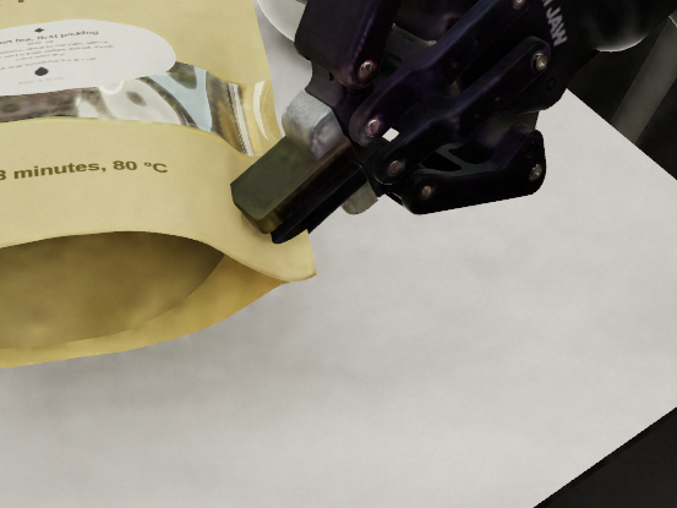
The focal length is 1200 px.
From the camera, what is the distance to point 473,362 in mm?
519

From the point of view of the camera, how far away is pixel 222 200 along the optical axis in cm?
35.5

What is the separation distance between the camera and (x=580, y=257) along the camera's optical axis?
0.57 metres

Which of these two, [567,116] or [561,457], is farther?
[567,116]

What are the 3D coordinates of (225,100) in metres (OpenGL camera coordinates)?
(-0.038, 0.051, -0.403)

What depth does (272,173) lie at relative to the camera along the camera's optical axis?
14.16 inches

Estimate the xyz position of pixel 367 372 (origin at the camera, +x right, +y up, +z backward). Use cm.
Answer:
(1.2, -5.1, -50.8)

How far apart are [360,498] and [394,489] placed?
0.58 inches

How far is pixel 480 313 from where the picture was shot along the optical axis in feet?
1.77

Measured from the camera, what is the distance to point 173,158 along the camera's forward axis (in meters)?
0.36

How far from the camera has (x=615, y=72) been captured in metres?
1.71

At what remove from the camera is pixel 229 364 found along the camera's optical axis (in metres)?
0.50

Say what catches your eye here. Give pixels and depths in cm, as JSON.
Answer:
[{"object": "tan tea pouch", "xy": [31, 157], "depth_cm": 34.5}]

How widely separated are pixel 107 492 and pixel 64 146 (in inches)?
6.33

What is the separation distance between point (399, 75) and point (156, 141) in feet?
0.25

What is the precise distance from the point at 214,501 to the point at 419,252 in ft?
0.54
